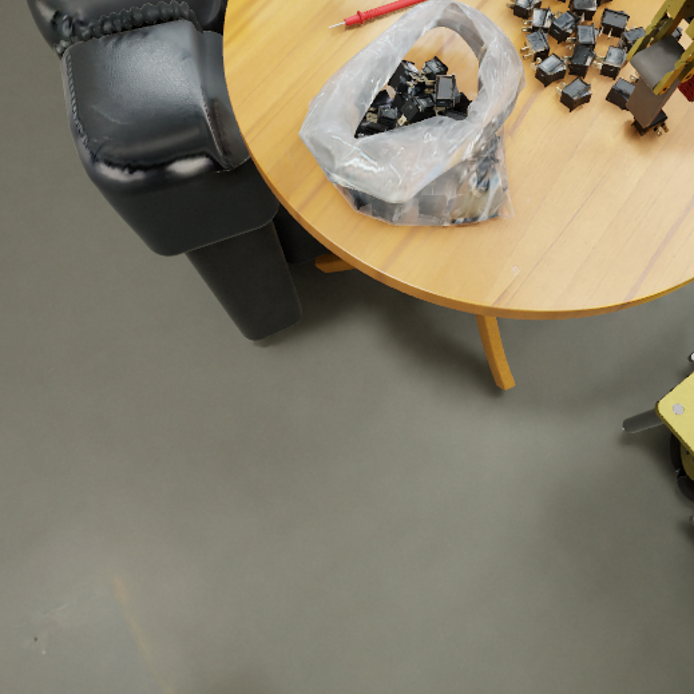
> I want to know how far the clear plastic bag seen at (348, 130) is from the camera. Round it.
40 cm
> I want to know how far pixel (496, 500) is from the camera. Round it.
94 cm
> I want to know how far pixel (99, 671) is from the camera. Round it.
91 cm
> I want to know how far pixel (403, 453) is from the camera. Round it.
96 cm
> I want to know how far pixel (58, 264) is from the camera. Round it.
106 cm
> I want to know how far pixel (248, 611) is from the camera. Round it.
92 cm
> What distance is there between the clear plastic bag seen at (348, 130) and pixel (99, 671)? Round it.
84 cm
